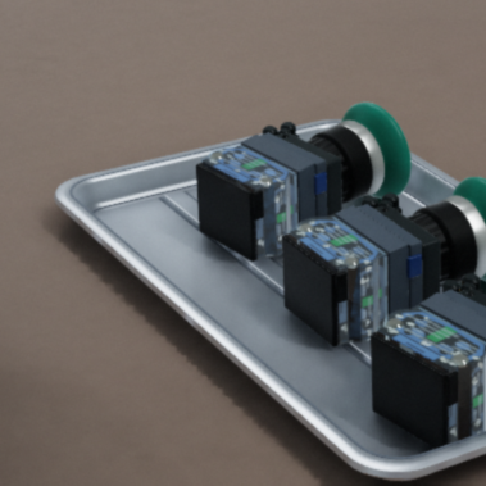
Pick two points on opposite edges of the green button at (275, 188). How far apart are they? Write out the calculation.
Real span ~ 8.6 cm
Endpoints: (198, 223), (403, 133)
Apparent span = sqrt((403 - 198)**2 + (223 - 133)**2) = 224 px
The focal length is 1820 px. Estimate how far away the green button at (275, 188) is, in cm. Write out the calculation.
Depth = focal length * real span / apparent span = 1820 * 8.6 / 224 = 69.9 cm
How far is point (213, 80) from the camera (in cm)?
84.3
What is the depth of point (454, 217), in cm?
63.6
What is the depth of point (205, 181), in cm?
67.7
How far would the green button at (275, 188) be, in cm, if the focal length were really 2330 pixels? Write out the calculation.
Depth = focal length * real span / apparent span = 2330 * 8.6 / 224 = 89.5 cm
